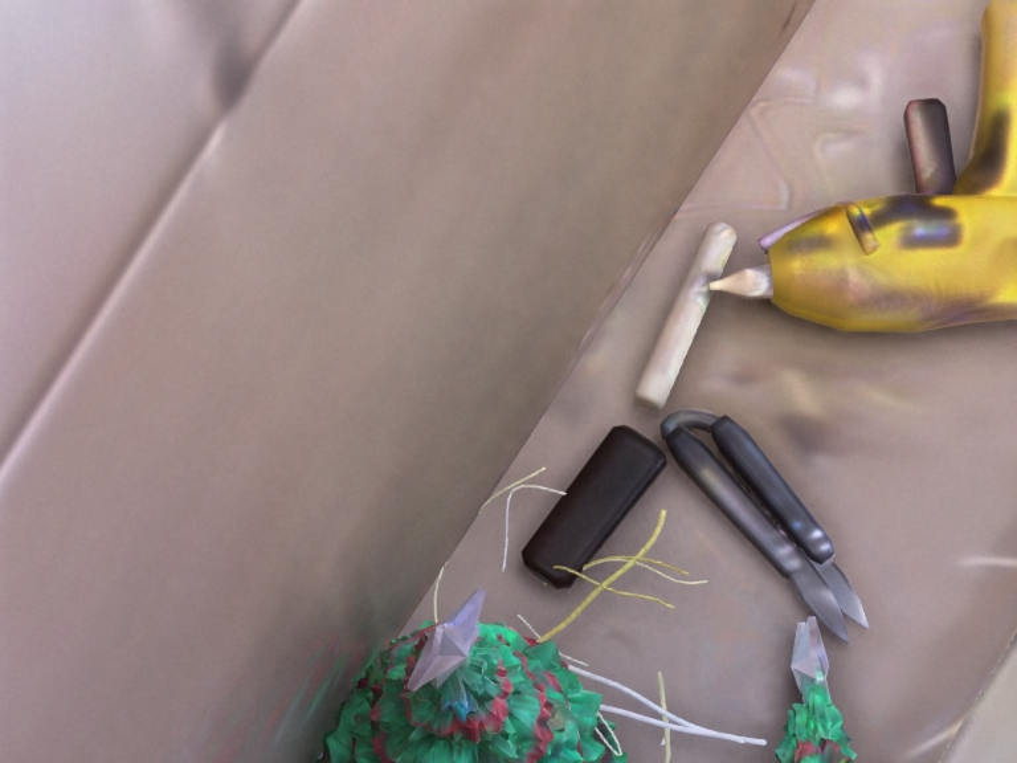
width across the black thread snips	0.022 m
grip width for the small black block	0.022 m
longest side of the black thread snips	0.094 m
